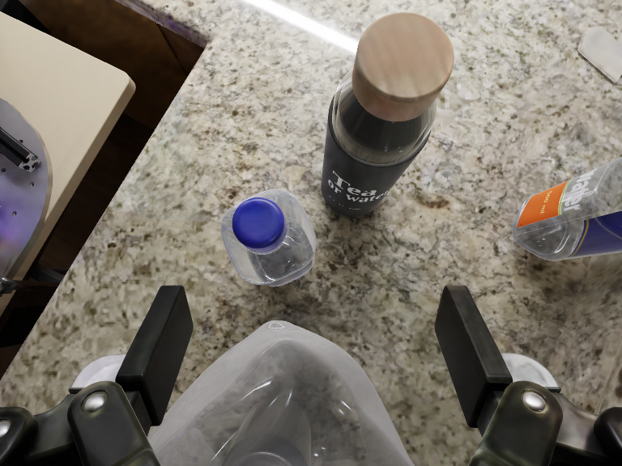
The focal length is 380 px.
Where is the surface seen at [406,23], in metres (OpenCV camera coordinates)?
(0.046, -0.101, 0.181)

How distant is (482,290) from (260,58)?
35.0 cm

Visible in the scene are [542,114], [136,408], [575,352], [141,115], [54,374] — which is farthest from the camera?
[141,115]

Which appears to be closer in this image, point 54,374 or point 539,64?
point 54,374

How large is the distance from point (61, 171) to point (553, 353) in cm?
58.8

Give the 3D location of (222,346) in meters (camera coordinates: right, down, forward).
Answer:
(-0.089, 0.115, 0.381)

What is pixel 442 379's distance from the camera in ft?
1.235

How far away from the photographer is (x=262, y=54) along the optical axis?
0.430m

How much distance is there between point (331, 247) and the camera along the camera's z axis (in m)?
0.396

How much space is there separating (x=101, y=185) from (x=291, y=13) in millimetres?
1171

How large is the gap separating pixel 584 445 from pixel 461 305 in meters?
0.043

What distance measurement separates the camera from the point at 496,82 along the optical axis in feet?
1.396

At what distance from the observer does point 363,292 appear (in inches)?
15.33

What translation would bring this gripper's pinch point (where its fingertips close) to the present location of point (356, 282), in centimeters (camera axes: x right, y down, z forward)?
(4.7, 3.4, 24.9)

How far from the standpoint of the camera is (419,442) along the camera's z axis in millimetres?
368

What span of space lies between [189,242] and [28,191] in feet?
0.727

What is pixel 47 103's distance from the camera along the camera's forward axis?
0.474 m

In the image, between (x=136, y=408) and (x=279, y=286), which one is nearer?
(x=136, y=408)

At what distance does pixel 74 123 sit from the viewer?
0.471 meters

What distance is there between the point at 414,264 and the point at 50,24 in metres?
0.880

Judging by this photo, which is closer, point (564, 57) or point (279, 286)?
point (279, 286)

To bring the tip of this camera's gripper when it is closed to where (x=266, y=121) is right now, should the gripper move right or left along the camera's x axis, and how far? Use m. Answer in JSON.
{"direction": "left", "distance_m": 0.050}

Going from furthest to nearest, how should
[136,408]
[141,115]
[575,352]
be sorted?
[141,115] → [575,352] → [136,408]

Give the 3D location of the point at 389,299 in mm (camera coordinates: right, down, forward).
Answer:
(81, 69, 388)

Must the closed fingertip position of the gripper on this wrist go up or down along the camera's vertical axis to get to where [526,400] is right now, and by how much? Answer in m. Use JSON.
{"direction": "down", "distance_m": 0.020}

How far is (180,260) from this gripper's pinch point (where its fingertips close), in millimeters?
287

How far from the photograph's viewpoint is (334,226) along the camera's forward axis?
0.400 metres
